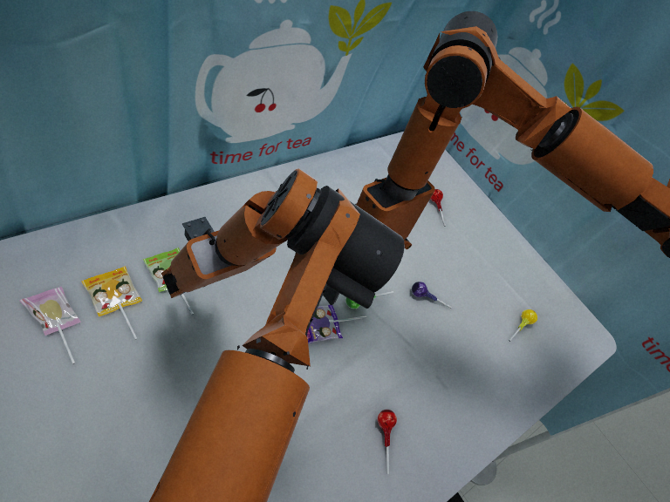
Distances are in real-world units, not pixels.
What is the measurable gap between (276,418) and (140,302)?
17.77 inches

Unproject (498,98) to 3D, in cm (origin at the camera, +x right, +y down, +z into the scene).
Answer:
(15.1, -14.1, 44.1)

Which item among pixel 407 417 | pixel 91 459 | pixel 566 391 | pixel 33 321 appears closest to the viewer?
pixel 91 459

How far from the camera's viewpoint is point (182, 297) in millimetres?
672

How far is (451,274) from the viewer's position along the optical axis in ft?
2.79

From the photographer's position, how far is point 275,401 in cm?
26.8

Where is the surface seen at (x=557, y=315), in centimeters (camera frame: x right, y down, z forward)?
(40.4, 11.8, 87.1)

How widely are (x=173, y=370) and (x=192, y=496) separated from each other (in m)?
0.40

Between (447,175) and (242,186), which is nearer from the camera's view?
(242,186)

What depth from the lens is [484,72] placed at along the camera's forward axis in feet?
1.30

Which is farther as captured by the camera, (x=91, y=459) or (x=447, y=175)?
(x=447, y=175)

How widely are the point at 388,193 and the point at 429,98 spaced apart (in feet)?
0.37

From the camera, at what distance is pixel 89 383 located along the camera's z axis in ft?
1.89

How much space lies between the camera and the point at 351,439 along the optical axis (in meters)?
0.63

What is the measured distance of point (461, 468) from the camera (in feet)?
2.15

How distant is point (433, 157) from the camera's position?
45.5 cm

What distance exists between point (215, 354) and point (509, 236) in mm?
621
